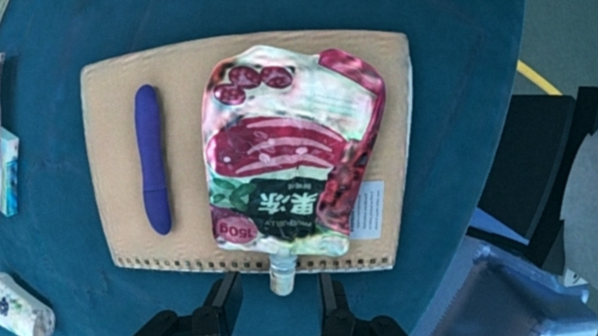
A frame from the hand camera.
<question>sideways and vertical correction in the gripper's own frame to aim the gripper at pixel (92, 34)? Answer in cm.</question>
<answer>14.7 cm to the left, then 17.7 cm up</answer>
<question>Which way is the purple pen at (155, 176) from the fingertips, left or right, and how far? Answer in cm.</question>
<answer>7.2 cm to the left</answer>
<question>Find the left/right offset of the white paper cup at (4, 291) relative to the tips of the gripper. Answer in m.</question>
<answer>0.348 m to the left</answer>
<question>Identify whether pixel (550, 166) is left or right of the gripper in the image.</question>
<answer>right</answer>
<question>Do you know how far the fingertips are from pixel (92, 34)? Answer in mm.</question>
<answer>234 mm</answer>
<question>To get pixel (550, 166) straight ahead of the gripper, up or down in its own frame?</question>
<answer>up</answer>
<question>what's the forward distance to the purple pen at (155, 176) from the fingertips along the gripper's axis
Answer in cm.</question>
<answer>1.0 cm</answer>
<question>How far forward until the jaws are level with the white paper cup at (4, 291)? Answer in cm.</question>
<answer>0.9 cm</answer>
